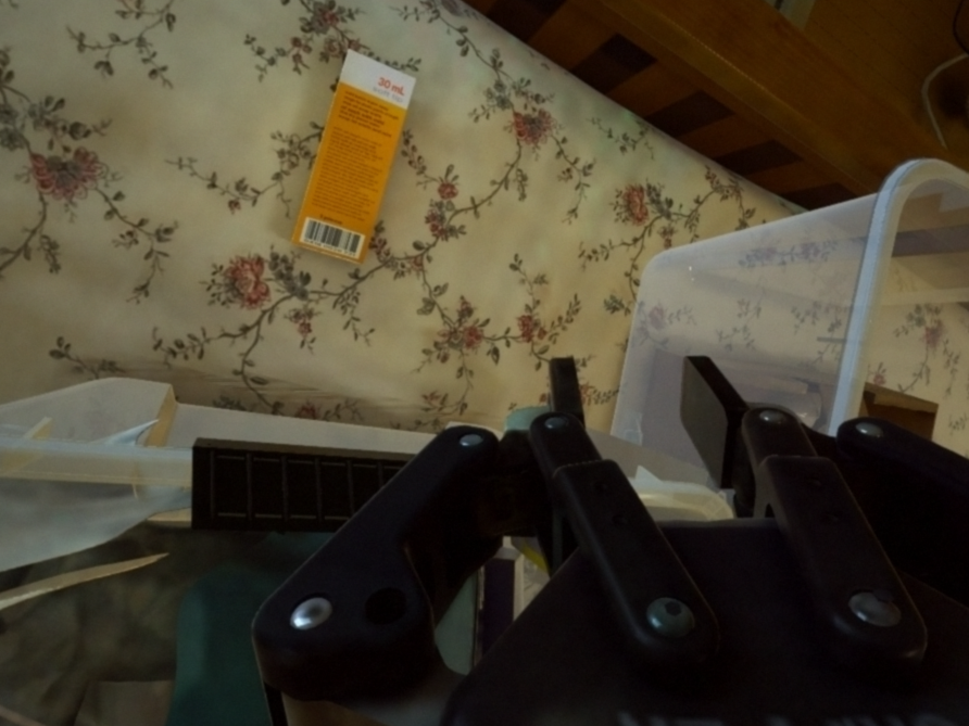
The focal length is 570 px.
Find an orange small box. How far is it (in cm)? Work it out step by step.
Location: (367, 89)
Edge pixels: (327, 253), (382, 64)
Span in pixels = √((382 - 327)² + (253 - 64)²) = 197 px
True span ≈ 13.8 cm
Distance = focal length · true span / span in pixels = 570 · 13.8 / 197 = 39.9 cm
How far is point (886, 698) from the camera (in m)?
0.067
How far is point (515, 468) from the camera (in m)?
0.119
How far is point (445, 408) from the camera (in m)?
0.489
